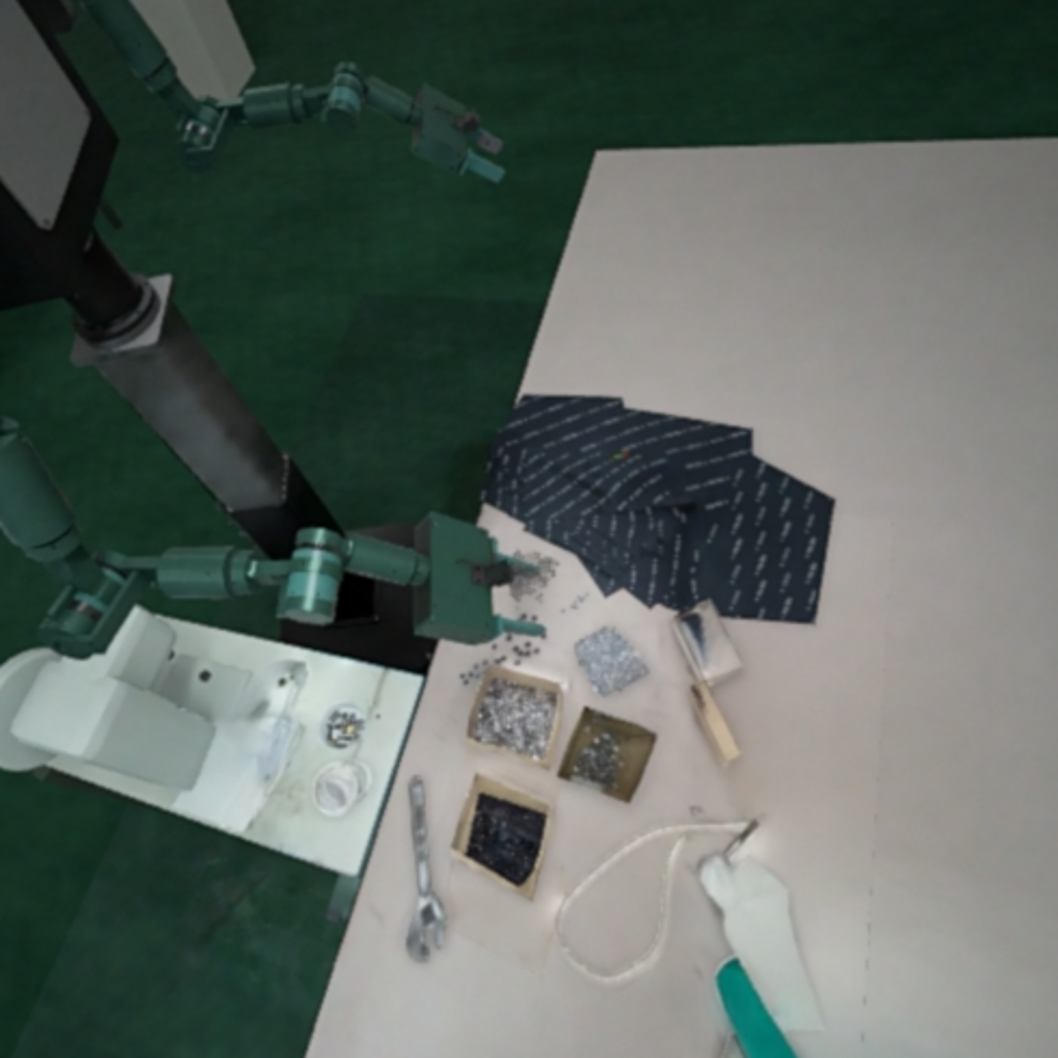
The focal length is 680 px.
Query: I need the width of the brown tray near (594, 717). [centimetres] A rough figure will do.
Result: About 14 cm.
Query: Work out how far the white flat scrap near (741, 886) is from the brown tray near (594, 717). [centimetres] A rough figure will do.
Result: About 36 cm.
